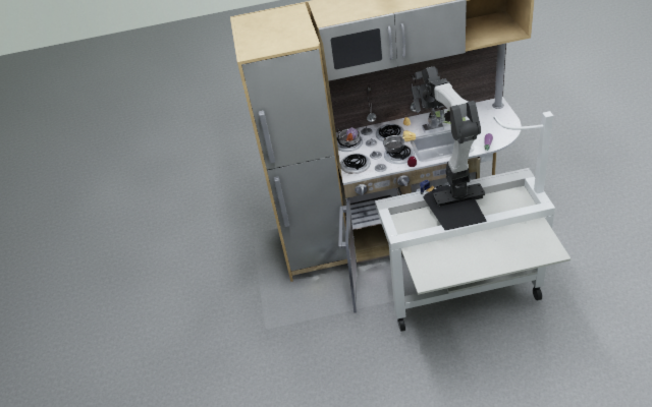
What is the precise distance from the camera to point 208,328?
3.04 m

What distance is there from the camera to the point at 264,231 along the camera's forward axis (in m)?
3.48

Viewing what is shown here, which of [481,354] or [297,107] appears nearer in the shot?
[297,107]

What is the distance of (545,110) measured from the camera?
12.971 feet

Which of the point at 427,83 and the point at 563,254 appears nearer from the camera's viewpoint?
the point at 563,254

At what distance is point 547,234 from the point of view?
2518mm

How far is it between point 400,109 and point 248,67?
3.102 feet

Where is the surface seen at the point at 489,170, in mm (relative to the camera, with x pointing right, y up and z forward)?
(897, 182, 3614)

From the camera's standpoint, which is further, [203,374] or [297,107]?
[203,374]

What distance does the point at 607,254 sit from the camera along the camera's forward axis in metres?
3.07

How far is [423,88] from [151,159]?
2044 mm

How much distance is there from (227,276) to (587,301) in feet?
5.51

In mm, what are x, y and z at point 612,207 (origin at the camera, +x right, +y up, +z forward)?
(1434, -18, 3293)

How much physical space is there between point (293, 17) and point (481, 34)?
0.79m

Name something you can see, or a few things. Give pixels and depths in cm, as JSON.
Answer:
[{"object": "gray oven door", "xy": [352, 275], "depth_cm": 290.0}, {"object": "freezer door", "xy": [286, 107], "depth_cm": 254.7}, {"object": "cupboard door", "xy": [414, 27], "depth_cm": 256.2}, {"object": "fridge door", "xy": [318, 225], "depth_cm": 298.2}, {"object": "microwave door", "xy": [339, 43], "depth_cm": 254.7}]

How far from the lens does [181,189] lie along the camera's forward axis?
12.552ft

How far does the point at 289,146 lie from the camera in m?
2.67

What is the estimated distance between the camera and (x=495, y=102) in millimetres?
3092
